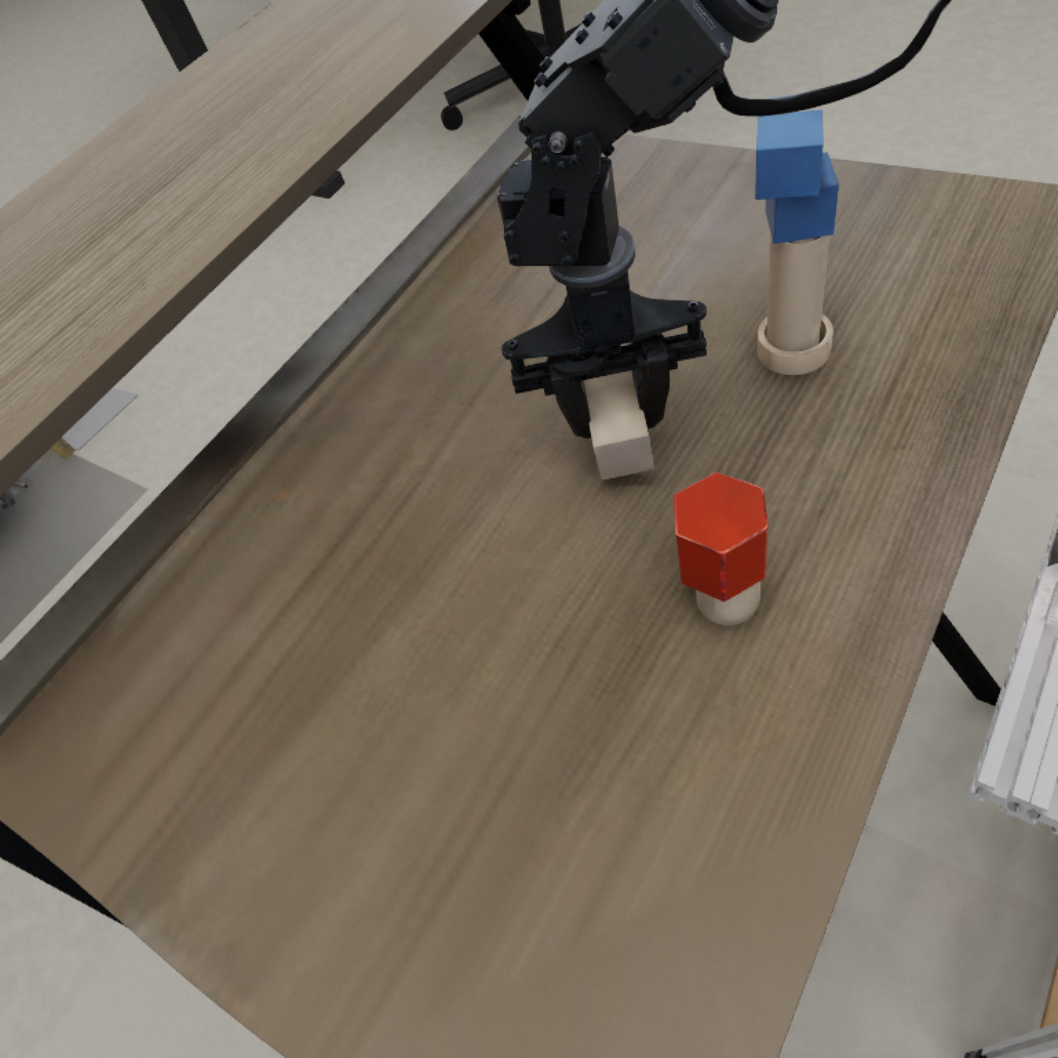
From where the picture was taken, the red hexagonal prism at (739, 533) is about 348 millimeters away.
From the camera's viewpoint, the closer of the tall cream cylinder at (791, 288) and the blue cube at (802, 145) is the blue cube.
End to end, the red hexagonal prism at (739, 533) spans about 58 millimeters.
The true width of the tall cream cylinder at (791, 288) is 29 millimeters.
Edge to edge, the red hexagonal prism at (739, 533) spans 39 millimeters.
